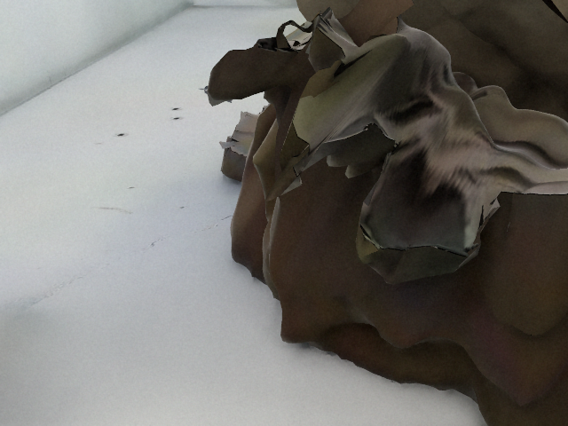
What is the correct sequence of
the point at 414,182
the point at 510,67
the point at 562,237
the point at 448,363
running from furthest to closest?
1. the point at 510,67
2. the point at 448,363
3. the point at 414,182
4. the point at 562,237

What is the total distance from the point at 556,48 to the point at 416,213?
20.5cm

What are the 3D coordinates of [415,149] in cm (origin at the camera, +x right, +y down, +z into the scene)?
(10.4, -5.0, 49.8)

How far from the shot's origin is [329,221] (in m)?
0.547

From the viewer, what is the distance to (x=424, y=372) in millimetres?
553

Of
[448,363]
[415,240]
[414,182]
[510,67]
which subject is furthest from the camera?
[510,67]

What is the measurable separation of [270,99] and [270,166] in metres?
0.069

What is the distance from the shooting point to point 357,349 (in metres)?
0.592

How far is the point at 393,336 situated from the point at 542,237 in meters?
0.153

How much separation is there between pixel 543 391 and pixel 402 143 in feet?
0.692

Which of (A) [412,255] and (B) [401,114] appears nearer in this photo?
(A) [412,255]

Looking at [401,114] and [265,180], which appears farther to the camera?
[265,180]

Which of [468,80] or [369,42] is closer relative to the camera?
[369,42]

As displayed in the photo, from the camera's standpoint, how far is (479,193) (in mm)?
477

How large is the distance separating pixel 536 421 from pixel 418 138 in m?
0.236

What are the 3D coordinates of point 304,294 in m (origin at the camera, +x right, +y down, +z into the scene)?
(0.019, 0.074, 0.572)

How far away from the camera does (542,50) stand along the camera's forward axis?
22.03 inches

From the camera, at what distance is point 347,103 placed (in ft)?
1.503

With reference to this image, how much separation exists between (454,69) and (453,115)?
6.07 inches

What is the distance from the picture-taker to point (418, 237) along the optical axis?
46.2cm

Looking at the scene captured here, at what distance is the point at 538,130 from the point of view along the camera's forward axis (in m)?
0.564

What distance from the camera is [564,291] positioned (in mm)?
428

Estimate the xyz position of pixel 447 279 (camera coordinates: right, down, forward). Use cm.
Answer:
(12.6, 5.1, 48.6)
